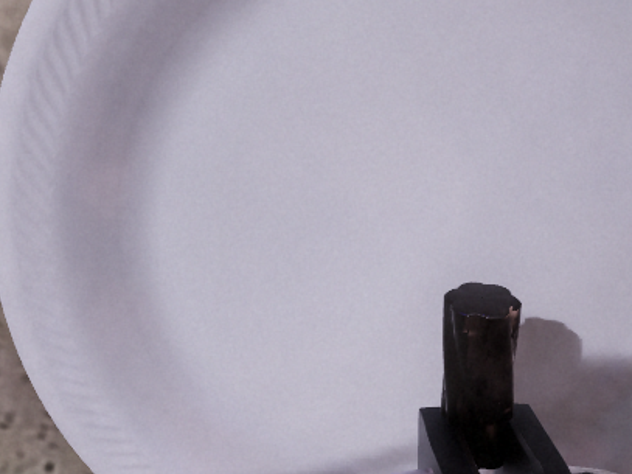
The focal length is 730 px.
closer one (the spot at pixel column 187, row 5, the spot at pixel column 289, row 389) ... the spot at pixel column 187, row 5
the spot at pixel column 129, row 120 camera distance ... 186 mm
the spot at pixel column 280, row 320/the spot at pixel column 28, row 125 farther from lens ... the spot at pixel column 280, row 320
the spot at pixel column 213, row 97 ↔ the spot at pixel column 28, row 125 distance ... 46 mm
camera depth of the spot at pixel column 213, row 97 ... 191 mm
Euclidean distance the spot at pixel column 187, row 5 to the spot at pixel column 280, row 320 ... 87 mm
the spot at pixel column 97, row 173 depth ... 185 mm
